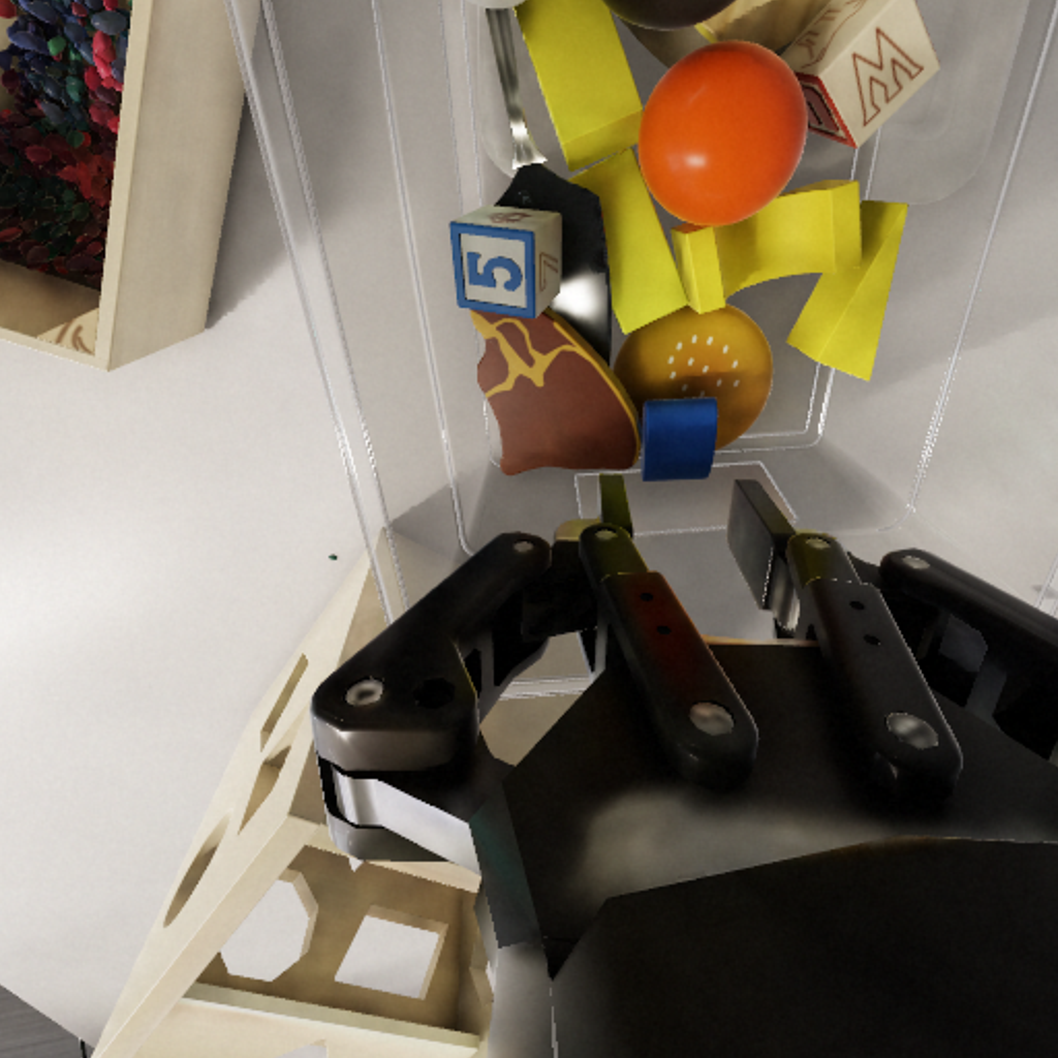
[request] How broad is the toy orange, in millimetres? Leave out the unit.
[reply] 50
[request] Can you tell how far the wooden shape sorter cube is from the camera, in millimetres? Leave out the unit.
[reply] 190
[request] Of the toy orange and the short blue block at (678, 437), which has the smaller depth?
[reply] toy orange
